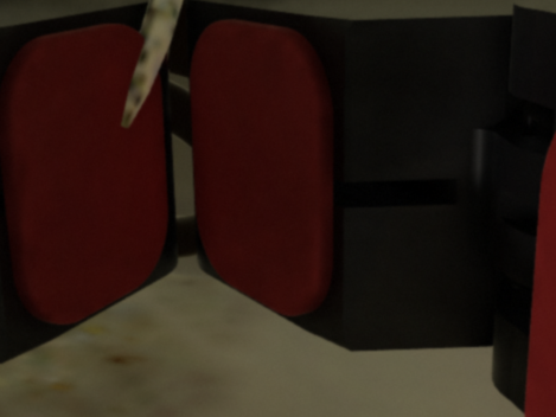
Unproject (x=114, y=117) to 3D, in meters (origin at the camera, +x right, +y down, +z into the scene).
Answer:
(-0.020, -0.011, 0.130)

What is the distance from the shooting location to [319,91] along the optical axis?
0.381 feet

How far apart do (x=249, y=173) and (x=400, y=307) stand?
0.081 feet

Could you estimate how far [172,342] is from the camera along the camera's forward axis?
0.588 ft

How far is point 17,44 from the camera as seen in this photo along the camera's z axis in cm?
11.7

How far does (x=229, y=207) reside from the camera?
0.136 metres

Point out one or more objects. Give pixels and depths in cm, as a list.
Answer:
- speckled off-white cord (139, 87): 13.3 cm

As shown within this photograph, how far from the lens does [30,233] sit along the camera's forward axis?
0.118m

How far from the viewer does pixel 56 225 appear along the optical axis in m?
0.122

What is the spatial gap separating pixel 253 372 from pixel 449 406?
3.2cm

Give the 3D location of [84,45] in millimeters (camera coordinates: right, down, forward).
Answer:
(-22, -19, 124)

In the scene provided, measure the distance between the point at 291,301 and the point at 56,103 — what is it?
1.41 inches

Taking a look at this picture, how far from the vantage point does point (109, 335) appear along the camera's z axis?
0.597ft

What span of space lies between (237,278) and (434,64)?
0.040 m

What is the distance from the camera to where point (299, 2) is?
132 mm
